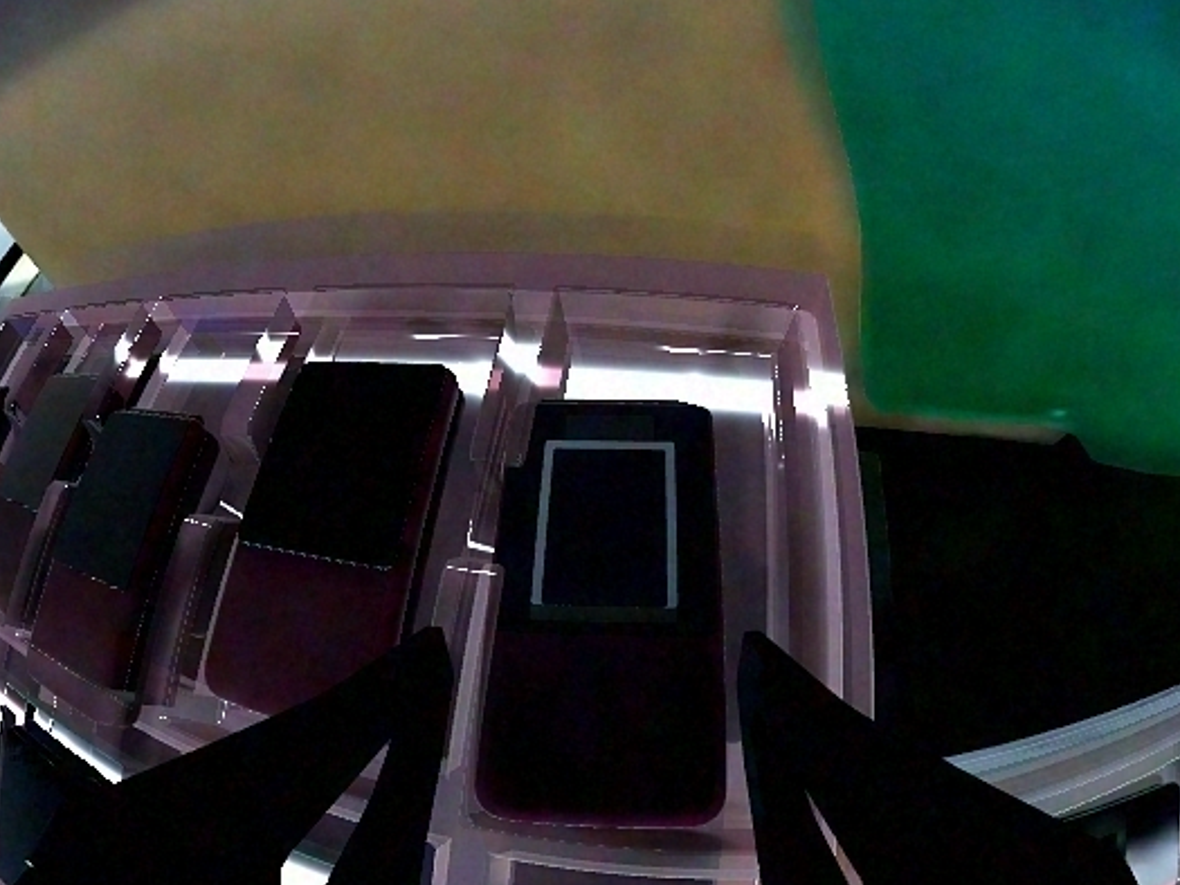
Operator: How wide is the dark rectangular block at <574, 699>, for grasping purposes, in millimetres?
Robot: 49
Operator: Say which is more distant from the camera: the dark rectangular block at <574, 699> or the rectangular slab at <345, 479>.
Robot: rectangular slab
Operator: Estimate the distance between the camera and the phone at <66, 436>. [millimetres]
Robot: 141
